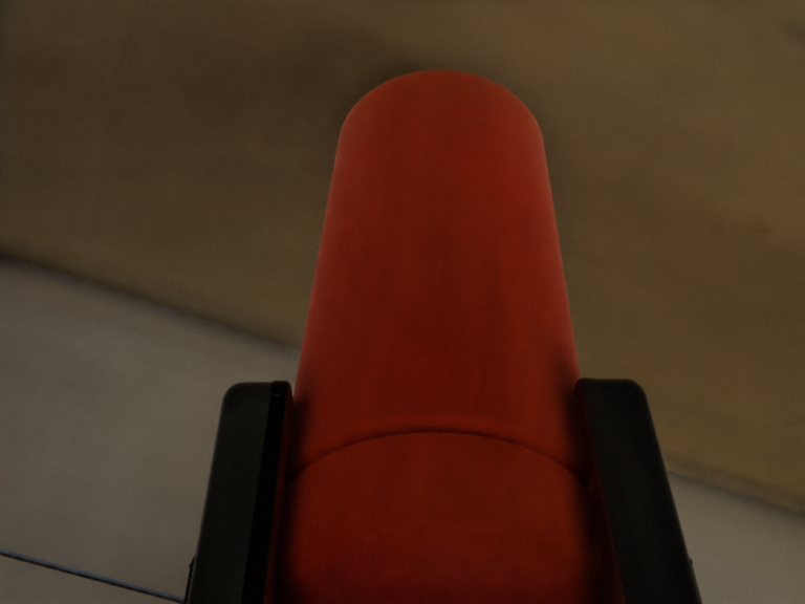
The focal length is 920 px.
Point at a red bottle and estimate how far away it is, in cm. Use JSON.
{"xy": [450, 315], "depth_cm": 9.9}
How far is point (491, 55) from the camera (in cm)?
17.8
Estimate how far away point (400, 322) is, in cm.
9.8
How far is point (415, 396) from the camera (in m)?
0.09
